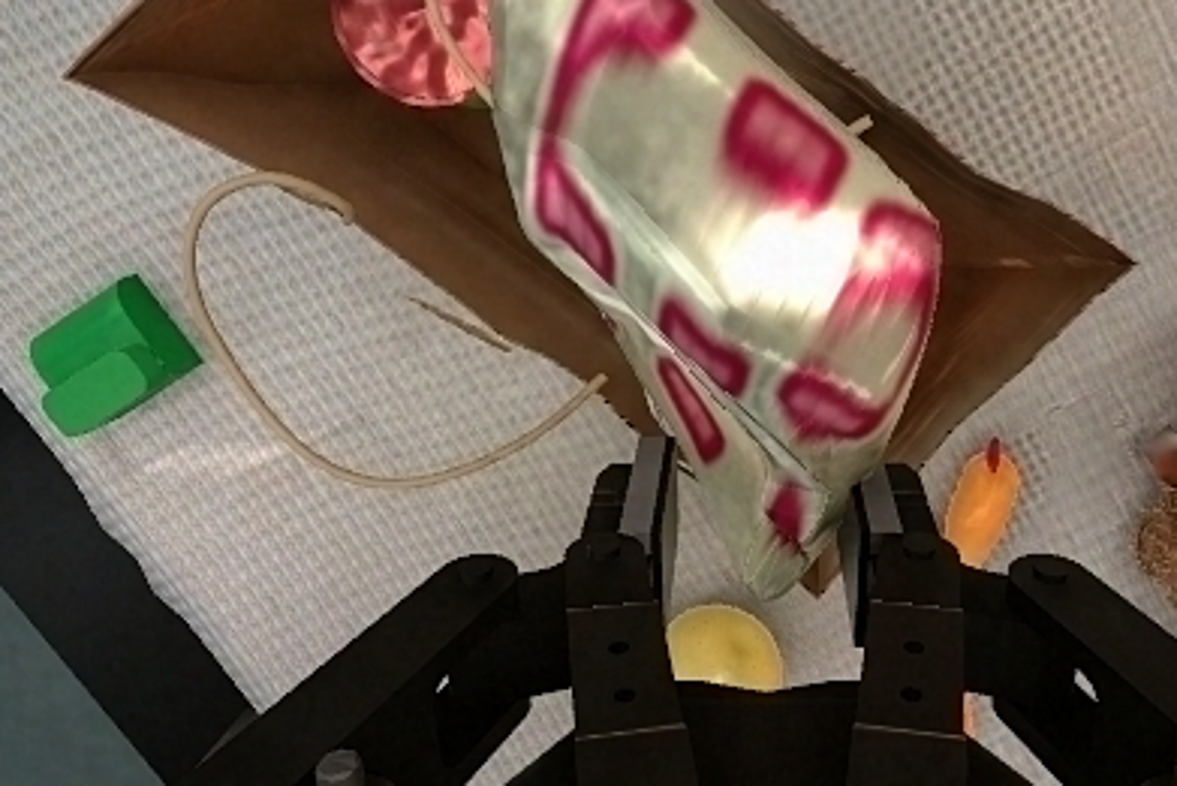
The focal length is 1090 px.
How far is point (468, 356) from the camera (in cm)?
61.5
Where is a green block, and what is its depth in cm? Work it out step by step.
Pixel: (115, 332)
Edge pixels: (72, 311), (137, 406)
Span in pixels = sqrt((137 - 72)**2 + (406 - 311)**2) = 115 px
True span ~ 6.4 cm
Distance from the camera = focal length * true span / span in pixels = 1090 * 6.4 / 115 = 60.7 cm
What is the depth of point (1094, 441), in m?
0.62
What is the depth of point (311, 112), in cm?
44.0
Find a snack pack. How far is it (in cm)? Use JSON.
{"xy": [657, 221], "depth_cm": 15.8}
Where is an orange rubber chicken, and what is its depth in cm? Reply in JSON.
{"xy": [994, 498], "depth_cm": 59.6}
